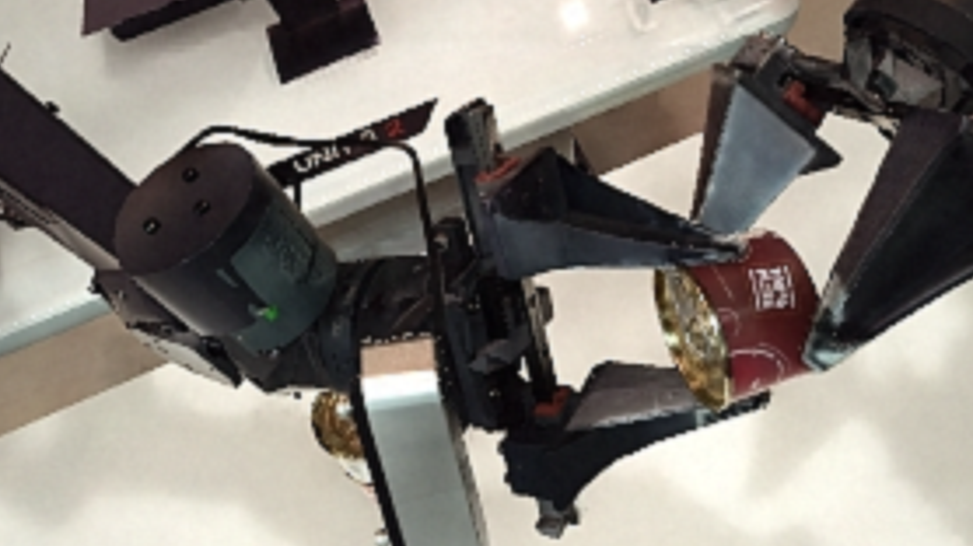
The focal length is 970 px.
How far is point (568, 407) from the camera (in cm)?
37.1
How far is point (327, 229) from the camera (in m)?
0.915
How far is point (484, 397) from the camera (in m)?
0.355
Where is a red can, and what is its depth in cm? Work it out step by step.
Pixel: (722, 355)
Edge pixels: (717, 266), (773, 384)
Size in pixels = sqrt((773 - 717)^2 + (384 - 266)^2) = 131 px
Actual size ≈ 4.3 cm
Depth = focal length * actual size / size in pixels = 970 * 4.3 / 131 = 31.8 cm
